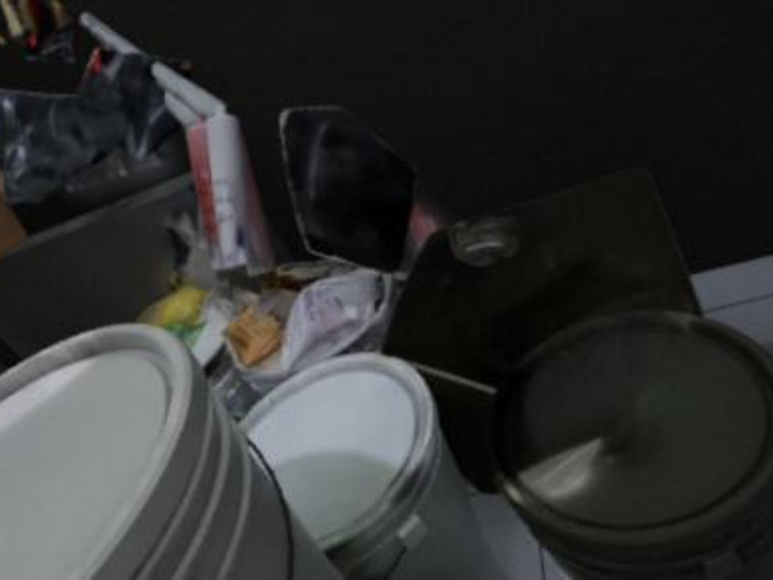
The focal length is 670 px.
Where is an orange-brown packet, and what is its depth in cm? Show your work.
Location: (252, 325)
Edge pixels: (233, 354), (293, 302)
Size in the image = √((293 - 233)² + (354 - 302)²) = 79 px
True size ≈ 13.4 cm
Distance from the camera = focal length × true size / size in the image = 670 × 13.4 / 79 = 113.6 cm
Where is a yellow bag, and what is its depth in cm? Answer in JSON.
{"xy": [178, 305], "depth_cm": 127.1}
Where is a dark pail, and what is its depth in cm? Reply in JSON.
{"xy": [600, 444], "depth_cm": 68.4}
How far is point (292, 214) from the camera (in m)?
1.38
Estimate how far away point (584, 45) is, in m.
1.08
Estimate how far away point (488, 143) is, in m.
1.22
